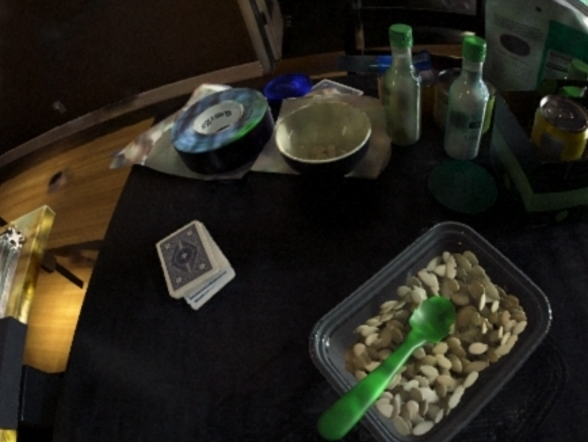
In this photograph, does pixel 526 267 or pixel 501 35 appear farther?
pixel 501 35

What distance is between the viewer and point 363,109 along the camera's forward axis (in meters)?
0.51

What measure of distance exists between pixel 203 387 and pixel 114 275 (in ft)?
0.71

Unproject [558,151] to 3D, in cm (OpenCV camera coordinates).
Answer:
(24.1, -7.4, 26.7)

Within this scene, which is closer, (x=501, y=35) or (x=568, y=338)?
(x=568, y=338)

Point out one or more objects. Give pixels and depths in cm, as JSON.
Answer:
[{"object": "clear lunch box", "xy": [481, 391], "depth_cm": 22.5}, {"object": "bowl", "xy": [309, 119], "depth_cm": 46.7}, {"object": "big tape roll", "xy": [244, 111], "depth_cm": 51.0}, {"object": "green round lid", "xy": [470, 190], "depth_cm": 39.8}]

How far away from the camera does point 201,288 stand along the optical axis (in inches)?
15.68

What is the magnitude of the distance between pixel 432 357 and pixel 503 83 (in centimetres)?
39.4

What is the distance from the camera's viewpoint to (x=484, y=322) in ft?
0.86

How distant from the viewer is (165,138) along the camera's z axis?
1.902 feet

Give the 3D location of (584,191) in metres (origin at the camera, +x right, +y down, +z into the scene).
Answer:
(0.312, -0.045, 0.303)

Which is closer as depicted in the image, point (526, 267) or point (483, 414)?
point (483, 414)

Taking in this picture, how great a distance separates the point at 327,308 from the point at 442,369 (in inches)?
5.27

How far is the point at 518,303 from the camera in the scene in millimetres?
266

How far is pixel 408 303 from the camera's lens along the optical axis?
0.30 m

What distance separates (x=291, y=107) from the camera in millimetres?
555

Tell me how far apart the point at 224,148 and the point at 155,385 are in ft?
1.02

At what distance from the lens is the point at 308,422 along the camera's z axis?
11.48 inches
